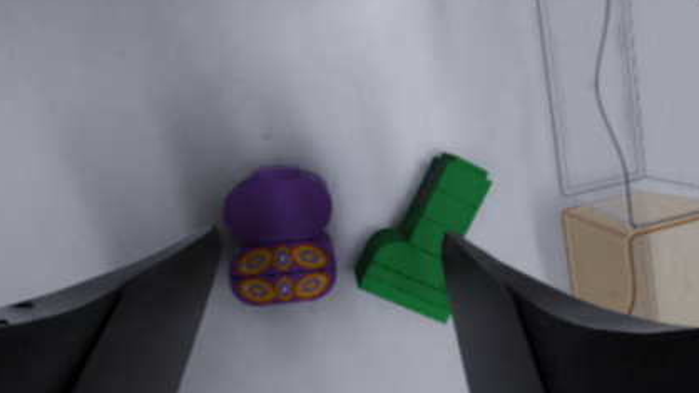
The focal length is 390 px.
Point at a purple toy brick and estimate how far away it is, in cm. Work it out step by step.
Pixel: (261, 265)
Edge pixels: (232, 258), (334, 248)
Apparent span = sqrt((334 - 232)^2 + (258 - 248)^2) = 102 px
Actual span ≈ 6.0 cm
Distance from the camera = focal length * actual span / apparent span = 390 * 6.0 / 102 = 22.9 cm
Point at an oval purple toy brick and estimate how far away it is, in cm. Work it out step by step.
Pixel: (286, 211)
Edge pixels: (222, 208), (331, 199)
Apparent span = sqrt((331 - 222)^2 + (208 - 199)^2) = 109 px
Actual span ≈ 6.3 cm
Distance from the camera = focal length * actual span / apparent span = 390 * 6.3 / 109 = 22.5 cm
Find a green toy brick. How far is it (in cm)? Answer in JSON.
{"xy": [387, 251], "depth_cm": 24.3}
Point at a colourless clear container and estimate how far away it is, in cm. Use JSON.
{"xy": [661, 119], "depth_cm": 26.9}
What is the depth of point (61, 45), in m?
0.23
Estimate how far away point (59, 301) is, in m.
0.08
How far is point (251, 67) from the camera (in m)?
0.25
